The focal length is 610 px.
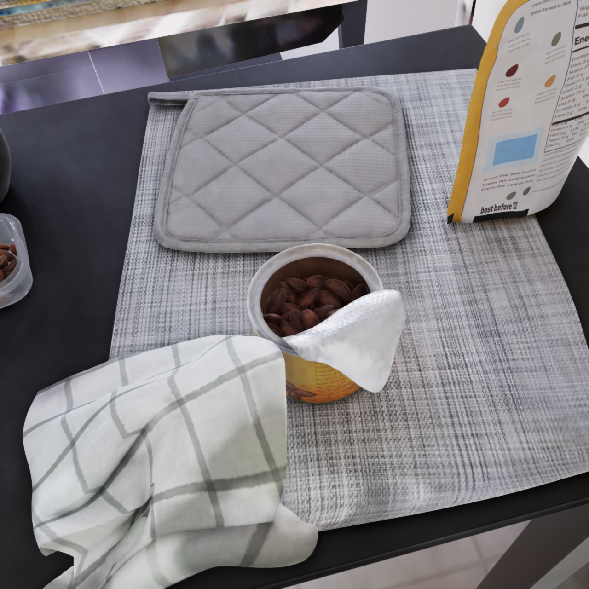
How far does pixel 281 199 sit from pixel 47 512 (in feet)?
0.951

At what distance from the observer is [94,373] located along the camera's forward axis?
1.357 ft

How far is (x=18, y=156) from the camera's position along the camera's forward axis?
1.894 ft

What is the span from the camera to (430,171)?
20.72 inches

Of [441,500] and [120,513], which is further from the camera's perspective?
[441,500]

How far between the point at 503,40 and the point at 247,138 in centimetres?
25.6

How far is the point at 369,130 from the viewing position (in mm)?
549

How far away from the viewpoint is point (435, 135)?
55.4cm

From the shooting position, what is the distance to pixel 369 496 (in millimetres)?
360

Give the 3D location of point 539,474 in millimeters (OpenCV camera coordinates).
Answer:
(143, 105, 356)

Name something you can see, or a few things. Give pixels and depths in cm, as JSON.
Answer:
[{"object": "almond", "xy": [343, 295], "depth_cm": 40.1}, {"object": "gray quilted pot holder", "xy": [280, 197], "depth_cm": 50.6}, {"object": "white checked towel", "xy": [170, 485], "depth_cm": 31.0}]

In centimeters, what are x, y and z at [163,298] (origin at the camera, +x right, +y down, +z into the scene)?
(-10.0, 0.3, 46.1)

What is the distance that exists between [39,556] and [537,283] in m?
0.376

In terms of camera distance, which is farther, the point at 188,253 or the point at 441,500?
the point at 188,253

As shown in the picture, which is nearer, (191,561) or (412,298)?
(191,561)

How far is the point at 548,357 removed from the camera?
409mm

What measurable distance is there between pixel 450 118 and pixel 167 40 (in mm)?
413

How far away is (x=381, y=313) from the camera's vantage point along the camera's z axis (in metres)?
0.355
